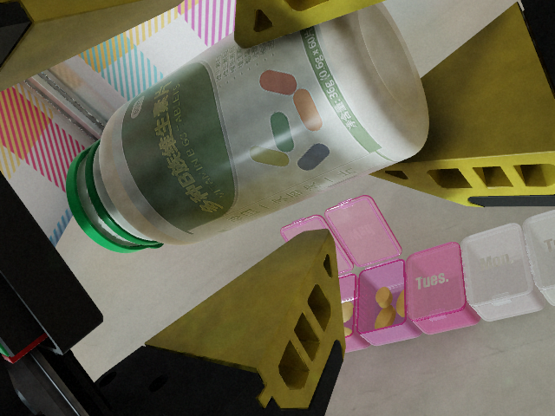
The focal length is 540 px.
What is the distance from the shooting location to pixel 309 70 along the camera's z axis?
11.7 cm

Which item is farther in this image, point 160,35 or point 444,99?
point 160,35

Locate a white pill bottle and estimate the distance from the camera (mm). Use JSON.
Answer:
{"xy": [205, 118], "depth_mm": 134}

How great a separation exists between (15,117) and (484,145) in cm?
76.0

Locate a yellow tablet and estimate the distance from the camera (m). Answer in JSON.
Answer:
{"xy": [382, 295], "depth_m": 0.285}

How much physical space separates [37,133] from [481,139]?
2.498 feet

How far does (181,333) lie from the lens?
15.4cm

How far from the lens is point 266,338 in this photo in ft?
0.418

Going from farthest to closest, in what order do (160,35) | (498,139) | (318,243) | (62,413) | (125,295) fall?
(160,35) → (125,295) → (318,243) → (498,139) → (62,413)

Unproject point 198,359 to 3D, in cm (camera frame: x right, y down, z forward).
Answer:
(-2.0, 3.8, 13.6)

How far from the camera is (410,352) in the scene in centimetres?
26.7

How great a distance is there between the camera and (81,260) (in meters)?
0.595

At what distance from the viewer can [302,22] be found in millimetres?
113

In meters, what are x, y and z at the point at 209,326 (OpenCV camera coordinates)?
(-0.019, 0.032, 0.149)

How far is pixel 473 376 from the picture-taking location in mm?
240

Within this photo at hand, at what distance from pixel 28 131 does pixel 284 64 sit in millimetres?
745

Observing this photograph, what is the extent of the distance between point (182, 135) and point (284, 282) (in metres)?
0.048

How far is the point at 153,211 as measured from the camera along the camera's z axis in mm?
152

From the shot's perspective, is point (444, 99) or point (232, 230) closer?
point (444, 99)
